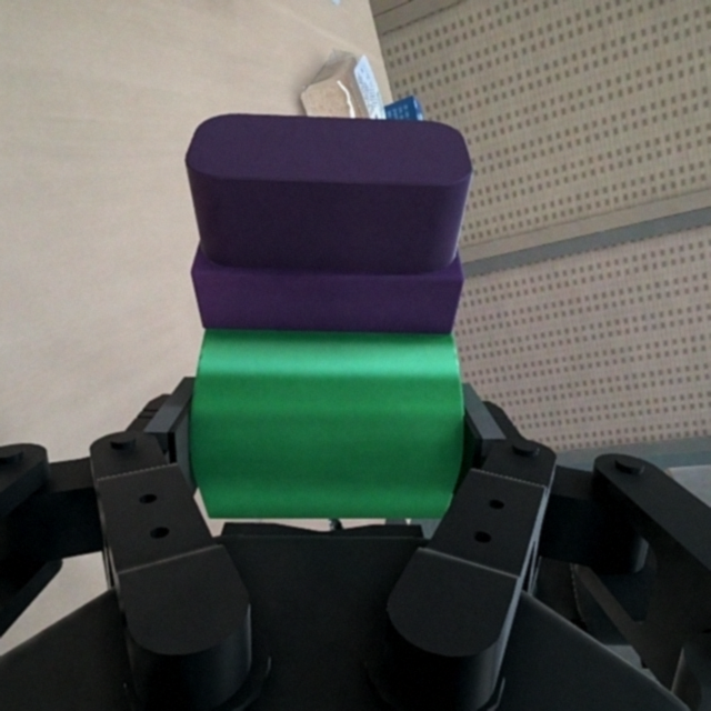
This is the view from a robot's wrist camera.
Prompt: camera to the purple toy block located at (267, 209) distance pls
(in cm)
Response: About 11.6 cm

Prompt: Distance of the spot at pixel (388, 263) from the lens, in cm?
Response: About 12.7 cm

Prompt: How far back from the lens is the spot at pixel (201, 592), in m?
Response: About 0.060 m

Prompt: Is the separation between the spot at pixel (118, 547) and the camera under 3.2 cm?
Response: No

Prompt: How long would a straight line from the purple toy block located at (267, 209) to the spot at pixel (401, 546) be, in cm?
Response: About 7.1 cm

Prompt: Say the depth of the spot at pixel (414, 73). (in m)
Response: About 1.161 m

